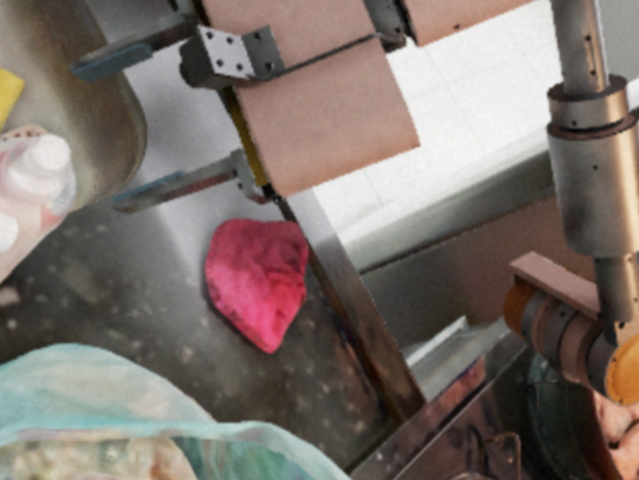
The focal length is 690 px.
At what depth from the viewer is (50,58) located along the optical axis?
808 mm

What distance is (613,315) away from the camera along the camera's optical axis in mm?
508

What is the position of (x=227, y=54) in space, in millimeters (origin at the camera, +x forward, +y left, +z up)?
(349, 47, 96)

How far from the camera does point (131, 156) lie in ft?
2.440

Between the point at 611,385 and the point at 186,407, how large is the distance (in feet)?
1.044

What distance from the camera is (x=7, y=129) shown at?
0.796 m

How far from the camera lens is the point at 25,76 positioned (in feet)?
2.691

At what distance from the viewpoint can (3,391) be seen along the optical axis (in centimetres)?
51.8

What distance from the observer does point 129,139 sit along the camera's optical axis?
75.3 cm

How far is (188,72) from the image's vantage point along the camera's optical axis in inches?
13.55

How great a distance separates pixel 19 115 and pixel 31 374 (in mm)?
390

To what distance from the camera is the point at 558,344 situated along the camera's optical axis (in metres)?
0.560

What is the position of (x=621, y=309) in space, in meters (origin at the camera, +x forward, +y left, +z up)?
(0.502, -0.216, -0.048)

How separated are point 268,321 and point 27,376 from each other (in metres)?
0.234

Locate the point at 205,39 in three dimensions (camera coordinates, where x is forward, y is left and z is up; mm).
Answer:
(337, 57, 100)
